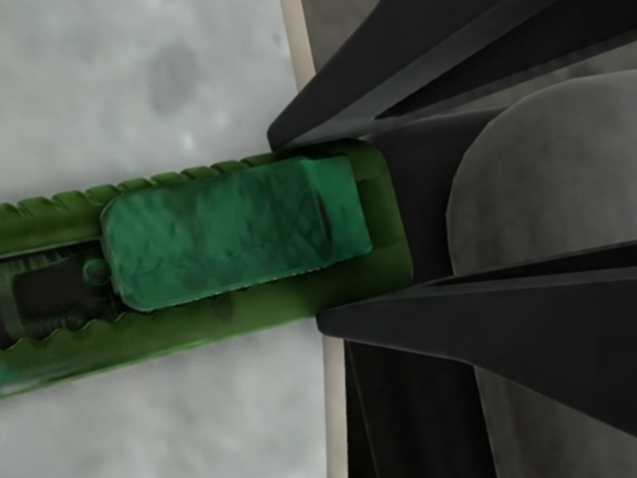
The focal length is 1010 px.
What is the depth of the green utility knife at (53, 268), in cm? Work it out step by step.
True size ≈ 2.3 cm
Endpoints: (34, 197), (83, 378)
Size in the image = sqrt((83 - 34)^2 + (378 - 197)^2) = 188 px
Depth = focal length * true size / size in the image = 1010 * 2.3 / 188 = 12.4 cm
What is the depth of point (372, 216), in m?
0.144
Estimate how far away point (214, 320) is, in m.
0.133
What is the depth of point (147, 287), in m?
0.126
